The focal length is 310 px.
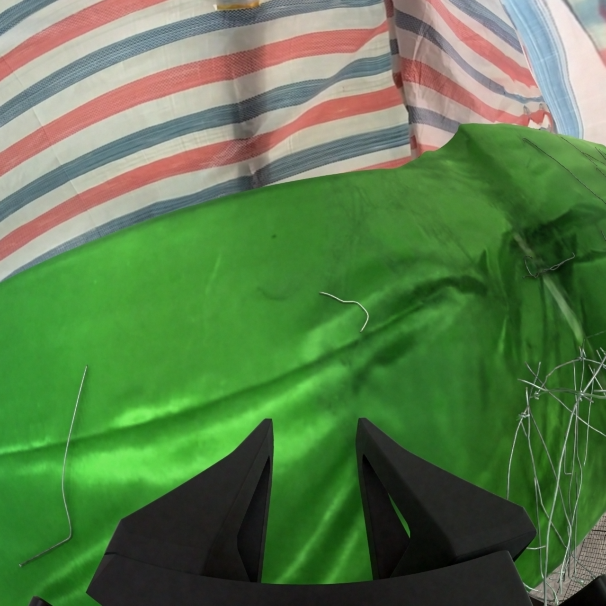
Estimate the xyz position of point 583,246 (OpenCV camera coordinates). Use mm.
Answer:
(313, -63, 238)

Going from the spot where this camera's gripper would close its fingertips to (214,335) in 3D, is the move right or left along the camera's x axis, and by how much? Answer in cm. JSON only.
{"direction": "left", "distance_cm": 6.6}

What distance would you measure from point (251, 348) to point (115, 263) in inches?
6.31

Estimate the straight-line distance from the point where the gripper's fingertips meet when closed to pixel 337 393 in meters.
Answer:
0.077

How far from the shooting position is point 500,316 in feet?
0.732

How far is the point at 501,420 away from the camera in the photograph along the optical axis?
17.5 cm

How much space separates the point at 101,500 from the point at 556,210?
0.515 metres

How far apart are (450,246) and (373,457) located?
0.762 feet

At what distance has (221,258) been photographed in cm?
24.2

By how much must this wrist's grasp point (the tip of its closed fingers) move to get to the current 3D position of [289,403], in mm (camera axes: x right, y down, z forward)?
(-13, 12, 71)

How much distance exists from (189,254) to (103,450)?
170 mm

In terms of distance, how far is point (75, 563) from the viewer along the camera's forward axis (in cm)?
11.8

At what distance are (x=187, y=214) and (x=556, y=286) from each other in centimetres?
38.5

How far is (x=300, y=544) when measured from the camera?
0.455 feet

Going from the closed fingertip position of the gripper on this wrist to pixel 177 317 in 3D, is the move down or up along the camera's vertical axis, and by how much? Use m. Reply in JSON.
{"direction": "up", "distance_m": 0.039}

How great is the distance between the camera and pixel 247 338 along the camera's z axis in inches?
8.12

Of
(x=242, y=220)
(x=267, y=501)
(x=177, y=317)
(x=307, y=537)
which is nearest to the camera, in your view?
(x=267, y=501)

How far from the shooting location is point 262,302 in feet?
0.724

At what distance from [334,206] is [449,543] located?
271 mm

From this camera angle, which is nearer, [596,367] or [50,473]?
[50,473]

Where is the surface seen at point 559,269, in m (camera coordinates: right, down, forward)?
(0.278, -0.036, 0.250)

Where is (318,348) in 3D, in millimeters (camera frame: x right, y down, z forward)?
(10, 30, 202)

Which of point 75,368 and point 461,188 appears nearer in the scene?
point 75,368

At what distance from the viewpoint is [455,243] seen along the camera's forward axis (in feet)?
0.862

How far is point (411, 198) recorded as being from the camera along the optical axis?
0.960 feet

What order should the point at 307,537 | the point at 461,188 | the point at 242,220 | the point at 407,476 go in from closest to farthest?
the point at 407,476, the point at 307,537, the point at 242,220, the point at 461,188
